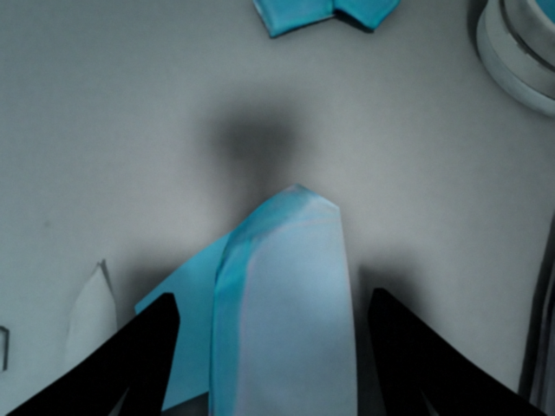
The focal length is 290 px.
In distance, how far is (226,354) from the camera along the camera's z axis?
3.83 inches

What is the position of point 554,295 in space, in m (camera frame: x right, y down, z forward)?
(0.089, 0.028, 0.093)

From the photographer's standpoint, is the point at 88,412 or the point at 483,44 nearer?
the point at 88,412

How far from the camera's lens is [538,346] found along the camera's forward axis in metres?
0.090

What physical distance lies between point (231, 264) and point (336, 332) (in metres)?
0.043

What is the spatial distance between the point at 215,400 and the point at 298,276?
0.158ft

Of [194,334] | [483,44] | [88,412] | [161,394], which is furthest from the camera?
[483,44]

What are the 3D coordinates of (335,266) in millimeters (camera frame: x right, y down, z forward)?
(20, 21, 102)

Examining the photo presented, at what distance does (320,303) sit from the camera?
0.322ft

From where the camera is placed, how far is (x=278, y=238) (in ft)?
0.346

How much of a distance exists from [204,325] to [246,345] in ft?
0.058

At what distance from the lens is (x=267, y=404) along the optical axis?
3.60 inches

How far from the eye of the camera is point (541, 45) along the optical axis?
4.00 inches

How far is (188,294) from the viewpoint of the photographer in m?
0.107

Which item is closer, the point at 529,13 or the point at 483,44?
the point at 529,13

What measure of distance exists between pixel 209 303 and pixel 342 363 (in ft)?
0.164

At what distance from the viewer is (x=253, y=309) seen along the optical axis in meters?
0.099
